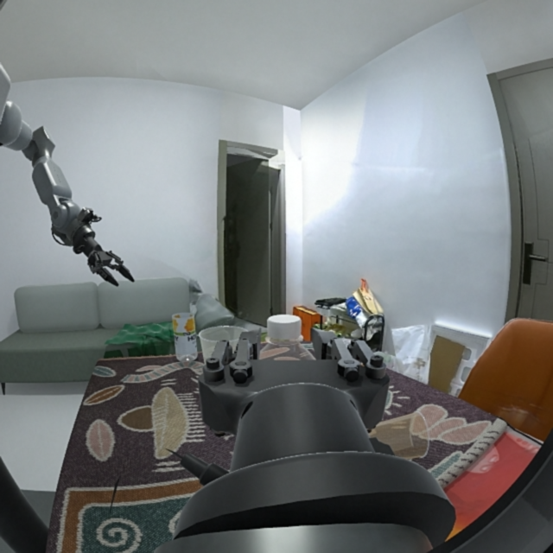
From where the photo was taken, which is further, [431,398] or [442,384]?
[442,384]

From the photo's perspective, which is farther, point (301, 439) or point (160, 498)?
point (160, 498)

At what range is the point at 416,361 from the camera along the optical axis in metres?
1.54

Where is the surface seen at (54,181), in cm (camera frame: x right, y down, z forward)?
(-64.7, -27.8, 56.7)

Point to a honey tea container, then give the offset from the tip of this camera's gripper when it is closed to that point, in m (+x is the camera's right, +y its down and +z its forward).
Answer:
(188, 349), offset (-0.234, 0.140, 0.421)

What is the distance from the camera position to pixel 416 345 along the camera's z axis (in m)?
1.53

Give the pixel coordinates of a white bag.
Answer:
(410, 359)

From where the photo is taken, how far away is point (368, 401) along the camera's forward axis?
0.343 feet

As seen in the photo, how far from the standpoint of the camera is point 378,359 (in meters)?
0.12

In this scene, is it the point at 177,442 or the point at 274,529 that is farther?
the point at 177,442

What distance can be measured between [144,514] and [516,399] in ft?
2.51

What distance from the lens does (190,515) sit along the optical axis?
37 mm

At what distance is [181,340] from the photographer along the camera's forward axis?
2.128 ft

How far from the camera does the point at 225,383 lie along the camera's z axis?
114 mm

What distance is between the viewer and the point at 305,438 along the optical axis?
0.200ft

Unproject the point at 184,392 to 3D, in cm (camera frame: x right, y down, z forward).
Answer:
(-19.2, 24.2, 50.7)

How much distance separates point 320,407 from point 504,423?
0.49m

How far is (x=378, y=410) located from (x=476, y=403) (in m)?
0.61

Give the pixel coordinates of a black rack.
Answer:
(363,315)

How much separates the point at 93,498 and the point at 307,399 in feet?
1.15
